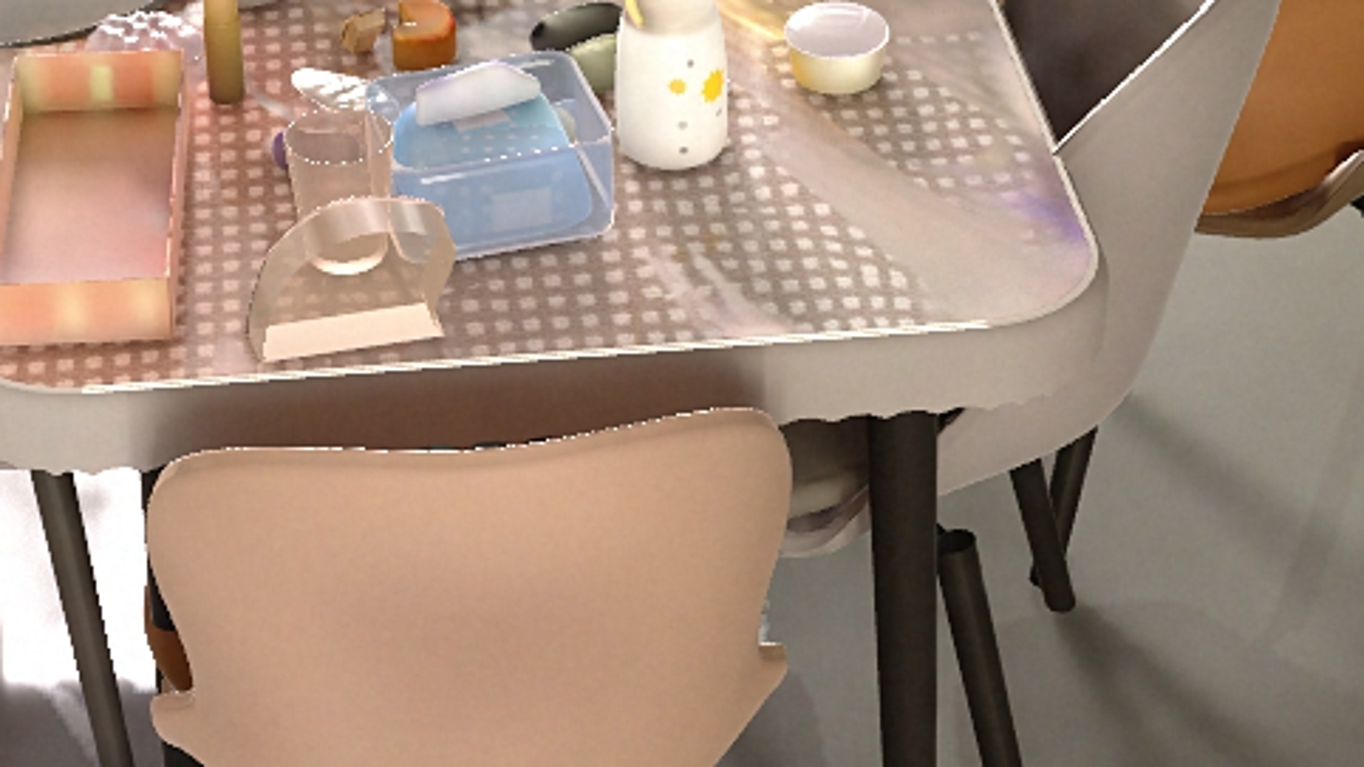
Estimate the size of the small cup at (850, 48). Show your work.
Real span ≈ 6.9 cm
Opposite edges: (790, 48), (885, 48)
Span in the image = 885 - 790 = 95 px
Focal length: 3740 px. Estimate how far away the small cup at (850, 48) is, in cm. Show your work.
Distance = focal length × real span / span in the image = 3740 × 6.9 / 95 = 271.6 cm
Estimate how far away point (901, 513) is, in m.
2.71
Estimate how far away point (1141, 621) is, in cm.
334.1
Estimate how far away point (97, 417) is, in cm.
248.9
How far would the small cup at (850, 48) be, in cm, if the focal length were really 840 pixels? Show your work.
Distance = focal length × real span / span in the image = 840 × 6.9 / 95 = 61.0 cm
